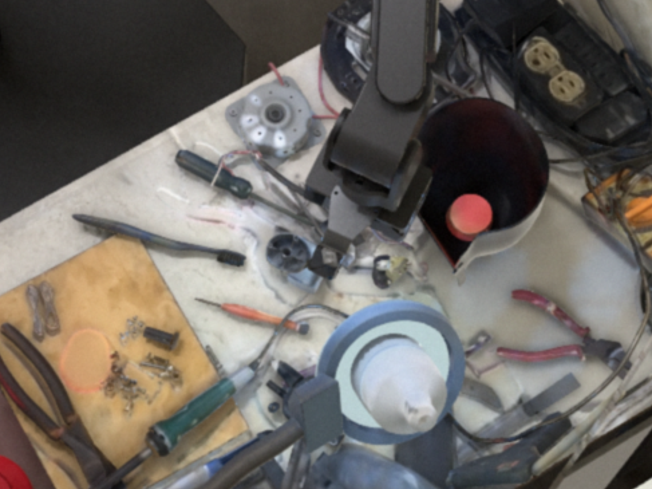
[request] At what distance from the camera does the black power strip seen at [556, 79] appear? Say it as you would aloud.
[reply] Two hundred thirty-one centimetres.
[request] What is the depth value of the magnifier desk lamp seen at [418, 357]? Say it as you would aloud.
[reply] One hundred ninety-six centimetres.
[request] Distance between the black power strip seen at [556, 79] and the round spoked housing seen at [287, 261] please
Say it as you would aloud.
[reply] Thirty-three centimetres.
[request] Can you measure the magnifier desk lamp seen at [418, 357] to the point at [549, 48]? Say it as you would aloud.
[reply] Forty-nine centimetres.
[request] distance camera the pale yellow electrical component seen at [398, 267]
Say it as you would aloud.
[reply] Two hundred twenty-seven centimetres.
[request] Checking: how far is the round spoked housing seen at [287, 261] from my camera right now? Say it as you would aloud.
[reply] Two hundred twenty-eight centimetres.
